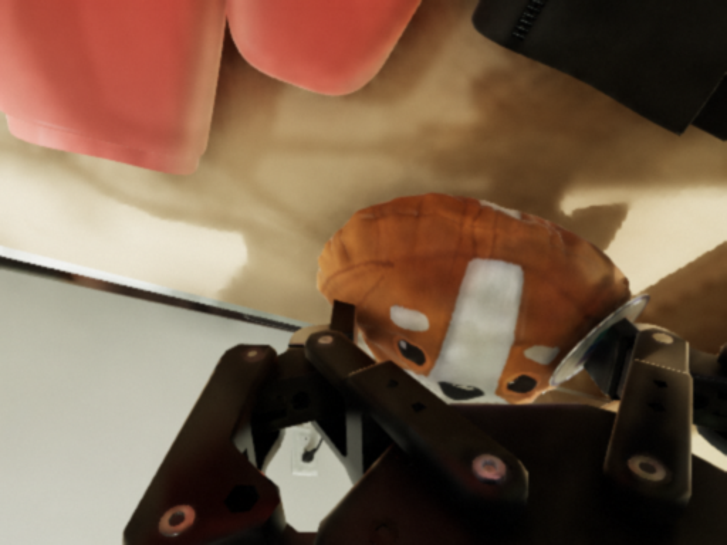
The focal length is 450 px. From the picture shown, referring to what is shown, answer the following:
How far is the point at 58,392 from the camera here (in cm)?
88.4

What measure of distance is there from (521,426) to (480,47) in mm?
95

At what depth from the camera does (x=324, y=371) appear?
0.357 feet

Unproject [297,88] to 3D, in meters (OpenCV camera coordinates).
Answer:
(-0.018, -0.050, 0.121)

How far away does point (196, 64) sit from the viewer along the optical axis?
94mm

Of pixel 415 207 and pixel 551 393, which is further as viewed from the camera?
pixel 551 393

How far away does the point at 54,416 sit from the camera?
856mm

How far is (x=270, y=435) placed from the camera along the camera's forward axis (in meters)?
0.118

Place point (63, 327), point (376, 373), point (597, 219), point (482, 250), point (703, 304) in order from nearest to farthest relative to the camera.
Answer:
point (376, 373) → point (482, 250) → point (597, 219) → point (703, 304) → point (63, 327)

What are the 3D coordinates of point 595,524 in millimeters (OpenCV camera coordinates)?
(37, 40, 71)

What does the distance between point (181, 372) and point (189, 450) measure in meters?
1.056

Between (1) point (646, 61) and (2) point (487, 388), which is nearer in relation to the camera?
(1) point (646, 61)

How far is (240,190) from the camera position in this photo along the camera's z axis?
146mm

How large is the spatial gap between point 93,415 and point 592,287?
3.338 ft

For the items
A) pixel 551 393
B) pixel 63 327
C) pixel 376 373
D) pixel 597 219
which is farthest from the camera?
pixel 63 327

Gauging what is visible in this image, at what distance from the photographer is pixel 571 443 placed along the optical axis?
0.286ft

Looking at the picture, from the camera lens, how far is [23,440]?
0.809m

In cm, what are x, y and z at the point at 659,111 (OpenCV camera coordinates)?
(7.8, -4.2, 11.7)

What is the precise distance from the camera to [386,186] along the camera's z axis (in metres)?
0.152

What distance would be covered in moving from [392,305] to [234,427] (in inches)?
2.44

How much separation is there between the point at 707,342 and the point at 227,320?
1.086m

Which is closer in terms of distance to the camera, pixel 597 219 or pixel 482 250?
pixel 482 250

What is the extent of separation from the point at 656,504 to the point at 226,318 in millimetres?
1206
